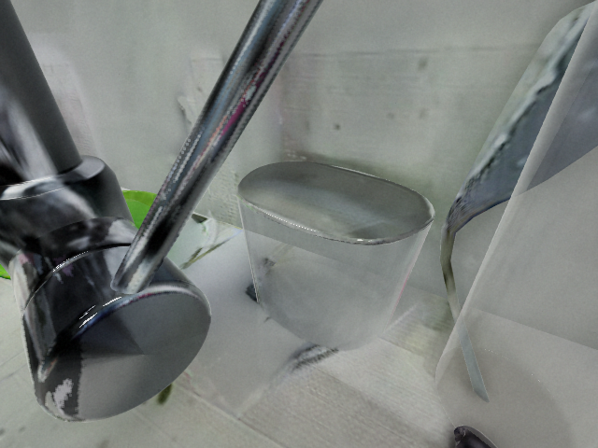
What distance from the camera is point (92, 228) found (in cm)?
8.5

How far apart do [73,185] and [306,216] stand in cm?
7.9

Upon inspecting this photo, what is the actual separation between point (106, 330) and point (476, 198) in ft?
0.409

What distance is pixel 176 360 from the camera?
81mm

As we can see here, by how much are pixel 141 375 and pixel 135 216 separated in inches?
5.58

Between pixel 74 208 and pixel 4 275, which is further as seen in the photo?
pixel 4 275

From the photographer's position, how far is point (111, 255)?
74mm

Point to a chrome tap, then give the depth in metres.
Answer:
[72,327], 0.057 metres

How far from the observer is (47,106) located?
0.265 feet

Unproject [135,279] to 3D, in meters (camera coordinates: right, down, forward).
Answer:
(-0.036, 0.012, 0.061)

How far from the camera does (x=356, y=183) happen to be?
5.48 inches

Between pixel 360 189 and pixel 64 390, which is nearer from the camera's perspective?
pixel 64 390

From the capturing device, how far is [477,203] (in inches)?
4.13

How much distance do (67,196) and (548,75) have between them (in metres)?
0.153

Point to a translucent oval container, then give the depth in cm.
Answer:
(315, 256), 11.0 cm

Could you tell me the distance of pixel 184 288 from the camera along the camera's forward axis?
0.241ft

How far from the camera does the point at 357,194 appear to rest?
0.129 m

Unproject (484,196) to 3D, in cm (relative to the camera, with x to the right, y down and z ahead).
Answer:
(7.0, -1.0, 10.4)
